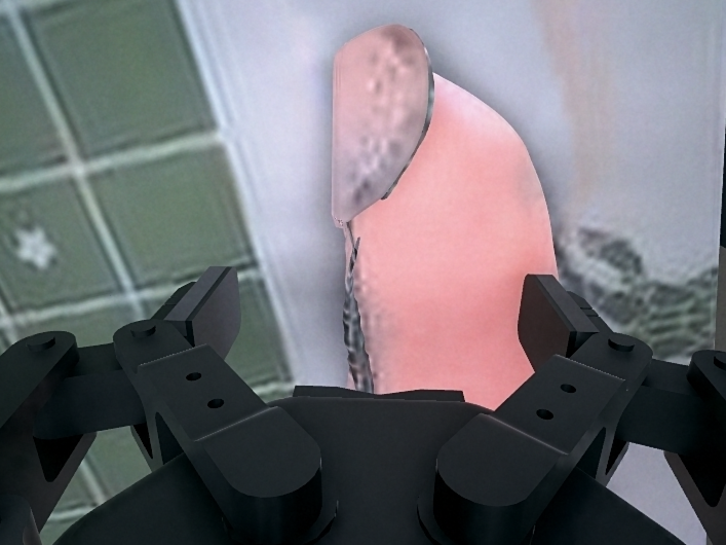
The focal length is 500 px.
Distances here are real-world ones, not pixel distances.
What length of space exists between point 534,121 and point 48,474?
15.2 centimetres

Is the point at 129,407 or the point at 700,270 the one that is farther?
the point at 700,270

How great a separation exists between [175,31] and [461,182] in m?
0.095

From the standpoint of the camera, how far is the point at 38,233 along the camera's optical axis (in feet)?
0.563

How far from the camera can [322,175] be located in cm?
16.1

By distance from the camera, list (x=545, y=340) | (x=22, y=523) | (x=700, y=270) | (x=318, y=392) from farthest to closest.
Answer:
(x=700, y=270), (x=545, y=340), (x=318, y=392), (x=22, y=523)

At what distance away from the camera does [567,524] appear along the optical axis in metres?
0.064

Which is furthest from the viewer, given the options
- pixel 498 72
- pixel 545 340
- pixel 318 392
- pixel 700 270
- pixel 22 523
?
pixel 700 270

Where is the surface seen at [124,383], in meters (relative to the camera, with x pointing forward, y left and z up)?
(0.104, 0.049, -0.023)

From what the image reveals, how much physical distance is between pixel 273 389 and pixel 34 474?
10.9 cm

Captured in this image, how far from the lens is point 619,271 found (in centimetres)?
17.1

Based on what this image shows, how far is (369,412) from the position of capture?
8.4 centimetres

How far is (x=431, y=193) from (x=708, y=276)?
10.3 centimetres

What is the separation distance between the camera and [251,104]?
0.153 meters

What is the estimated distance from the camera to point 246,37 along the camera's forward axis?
146 mm

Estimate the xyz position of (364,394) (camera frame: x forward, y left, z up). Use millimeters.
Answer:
(91, 0, -22)

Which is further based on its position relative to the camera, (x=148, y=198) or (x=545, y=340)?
(x=148, y=198)

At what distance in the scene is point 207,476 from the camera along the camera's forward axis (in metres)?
0.066

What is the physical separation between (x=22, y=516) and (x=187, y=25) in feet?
0.425

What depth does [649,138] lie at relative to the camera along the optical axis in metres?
0.154

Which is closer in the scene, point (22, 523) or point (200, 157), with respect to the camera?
point (22, 523)

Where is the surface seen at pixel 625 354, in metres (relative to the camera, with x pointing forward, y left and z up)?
(0.101, -0.053, -0.017)

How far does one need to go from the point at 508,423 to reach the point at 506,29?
0.117 metres
